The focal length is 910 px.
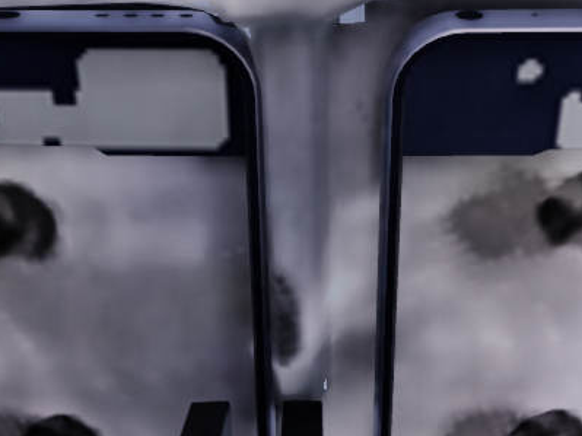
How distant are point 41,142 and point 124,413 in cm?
5.9

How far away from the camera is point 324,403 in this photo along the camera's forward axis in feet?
0.539

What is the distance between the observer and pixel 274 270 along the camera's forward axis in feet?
0.466

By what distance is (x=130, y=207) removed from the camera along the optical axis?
0.479 ft

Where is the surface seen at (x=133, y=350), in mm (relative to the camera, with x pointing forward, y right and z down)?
(162, -28, 24)

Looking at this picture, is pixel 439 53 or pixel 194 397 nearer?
pixel 439 53

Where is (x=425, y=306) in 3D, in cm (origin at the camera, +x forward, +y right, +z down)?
(15.4, 2.3, 1.5)

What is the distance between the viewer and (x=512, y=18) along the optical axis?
12.1 centimetres

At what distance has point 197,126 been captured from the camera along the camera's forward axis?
0.437 ft

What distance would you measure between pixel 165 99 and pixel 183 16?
0.50 inches

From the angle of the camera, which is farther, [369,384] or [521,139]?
[369,384]

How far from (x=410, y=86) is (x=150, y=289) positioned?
5.8 centimetres

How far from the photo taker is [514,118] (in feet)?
0.421

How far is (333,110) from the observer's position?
0.444 ft

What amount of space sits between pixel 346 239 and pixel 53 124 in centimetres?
4.9

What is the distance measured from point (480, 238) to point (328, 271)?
0.083 feet

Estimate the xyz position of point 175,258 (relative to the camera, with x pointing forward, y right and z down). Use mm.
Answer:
(151, -19, 7)

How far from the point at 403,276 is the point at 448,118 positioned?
33 millimetres

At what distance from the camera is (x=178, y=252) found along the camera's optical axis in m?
0.150

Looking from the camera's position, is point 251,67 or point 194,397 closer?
point 251,67

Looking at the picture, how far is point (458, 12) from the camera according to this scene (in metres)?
0.123
